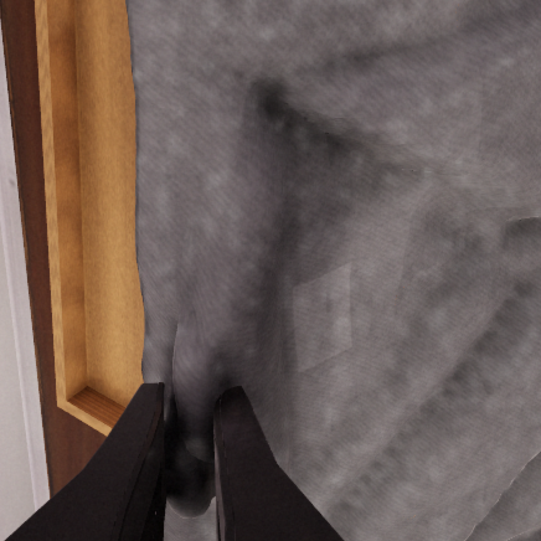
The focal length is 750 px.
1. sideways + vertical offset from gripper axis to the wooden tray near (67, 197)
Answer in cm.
7.5 left; 7.8 down
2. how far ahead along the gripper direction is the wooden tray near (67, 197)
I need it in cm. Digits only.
22.8
